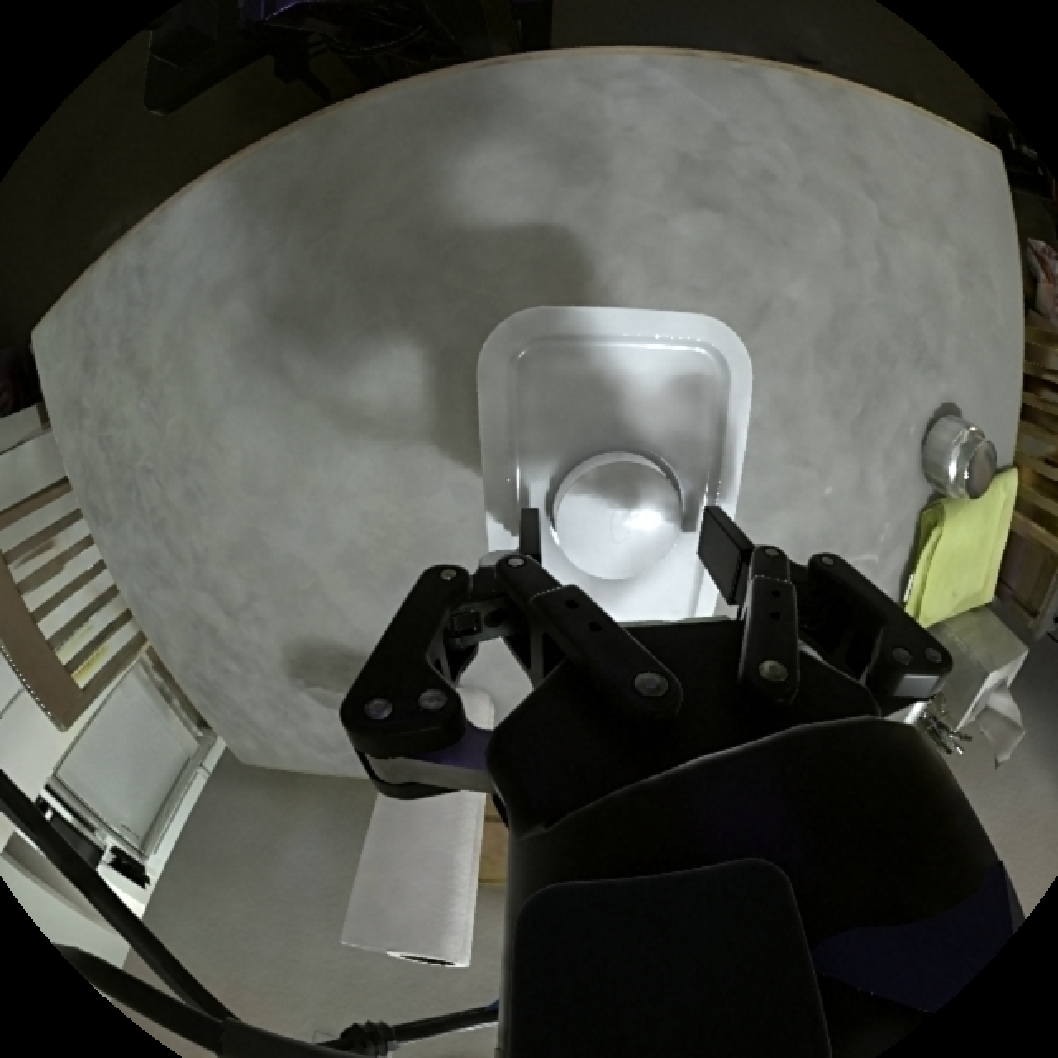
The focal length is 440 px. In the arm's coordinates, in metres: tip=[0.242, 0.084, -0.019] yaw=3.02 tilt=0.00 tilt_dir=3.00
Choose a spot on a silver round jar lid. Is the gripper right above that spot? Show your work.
Silver round jar lid: at (976, 452)
Where the gripper would land: (618, 514)
Error right in the image: about 0.376 m
Error up in the image: about 0.018 m
Image right, in the arm's axes = (cos(yaw), sin(yaw)) = (cos(3.02), sin(3.02)) = (-0.993, 0.121)
Image up, in the arm's axes = (-sin(yaw), cos(yaw)) = (-0.121, -0.993)
Move = error right * image right + error up * image up = 0.376 * (-0.993, 0.121) + 0.018 * (-0.121, -0.993) = (-0.376, 0.028) m
Goal = tip + move = (0.242, 0.084) + (-0.376, 0.028) = (-0.134, 0.112) m
Distance to move = sqrt((-0.376)^2 + 0.028^2) = 0.377 m
Lined up (within 0.02 m)? 0.377 >= 0.02, so no
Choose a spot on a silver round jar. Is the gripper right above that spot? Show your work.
Silver round jar: at (943, 438)
Where the gripper would land: (618, 514)
Error right in the image: about 0.360 m
Error up in the image: about 0.018 m
Image right, in the arm's axes = (cos(yaw), sin(yaw)) = (cos(3.02), sin(3.02)) = (-0.993, 0.121)
Image up, in the arm's axes = (-sin(yaw), cos(yaw)) = (-0.121, -0.993)
Move = error right * image right + error up * image up = 0.360 * (-0.993, 0.121) + 0.018 * (-0.121, -0.993) = (-0.360, 0.026) m
Goal = tip + move = (0.242, 0.084) + (-0.360, 0.026) = (-0.118, 0.110) m
Distance to move = sqrt((-0.360)^2 + 0.026^2) = 0.361 m
Lined up (within 0.02 m)? 0.361 >= 0.02, so no
